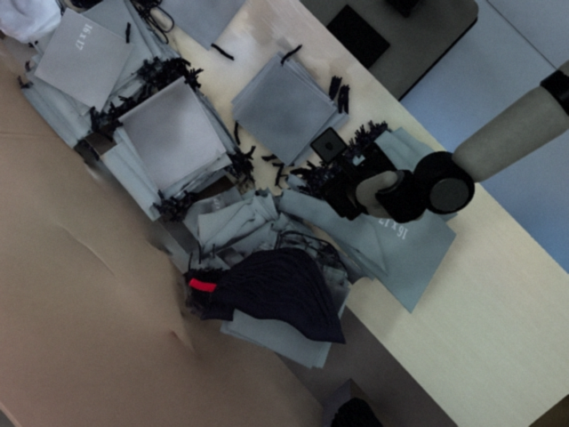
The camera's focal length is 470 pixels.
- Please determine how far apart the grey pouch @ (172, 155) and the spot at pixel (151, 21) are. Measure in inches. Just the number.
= 14.2
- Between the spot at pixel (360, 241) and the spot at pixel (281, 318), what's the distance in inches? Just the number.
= 9.2
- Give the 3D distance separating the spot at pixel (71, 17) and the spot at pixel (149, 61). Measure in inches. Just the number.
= 7.7
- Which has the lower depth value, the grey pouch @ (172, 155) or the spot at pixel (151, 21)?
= grey pouch @ (172, 155)
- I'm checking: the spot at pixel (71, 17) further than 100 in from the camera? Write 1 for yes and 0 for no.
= 0
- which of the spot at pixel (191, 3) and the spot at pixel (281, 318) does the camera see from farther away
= spot at pixel (191, 3)
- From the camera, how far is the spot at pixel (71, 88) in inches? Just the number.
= 39.8
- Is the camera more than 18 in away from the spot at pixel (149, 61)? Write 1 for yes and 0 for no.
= 1
